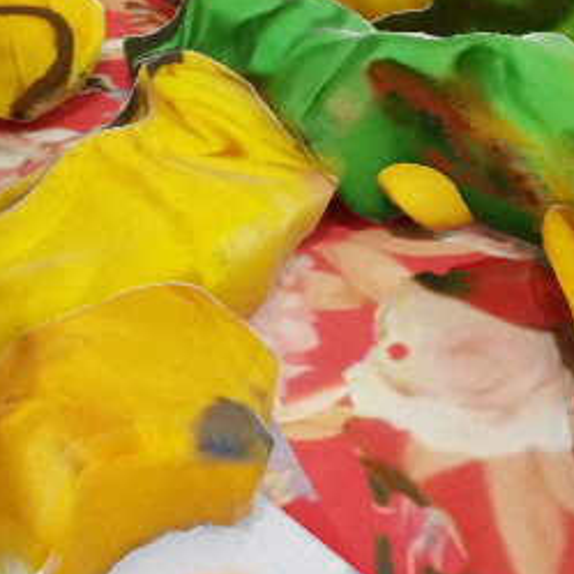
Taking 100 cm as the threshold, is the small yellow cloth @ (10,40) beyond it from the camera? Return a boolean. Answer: False
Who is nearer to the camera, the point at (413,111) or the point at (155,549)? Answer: The point at (155,549)
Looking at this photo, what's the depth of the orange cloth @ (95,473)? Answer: About 41.2 cm
